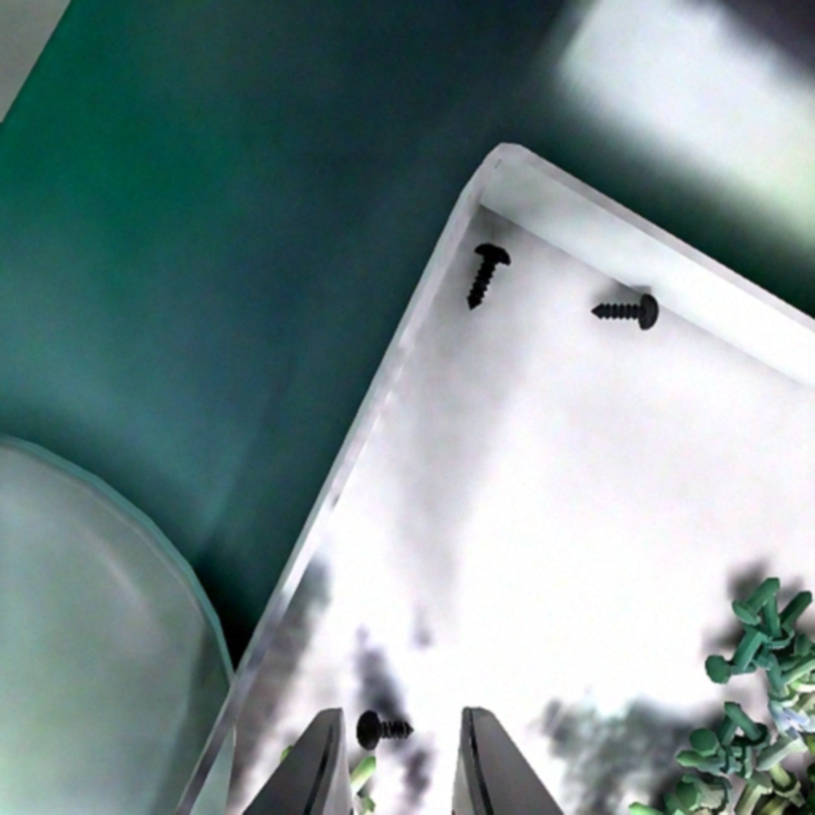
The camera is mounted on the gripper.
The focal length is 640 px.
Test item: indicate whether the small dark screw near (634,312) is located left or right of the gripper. right
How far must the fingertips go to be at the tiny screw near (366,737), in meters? 0.008
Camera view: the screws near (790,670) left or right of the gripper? right
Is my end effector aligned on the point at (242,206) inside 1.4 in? no
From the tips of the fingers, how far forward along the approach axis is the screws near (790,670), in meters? 0.020
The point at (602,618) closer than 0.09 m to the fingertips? yes
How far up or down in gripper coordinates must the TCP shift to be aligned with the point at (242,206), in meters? up: 0.072
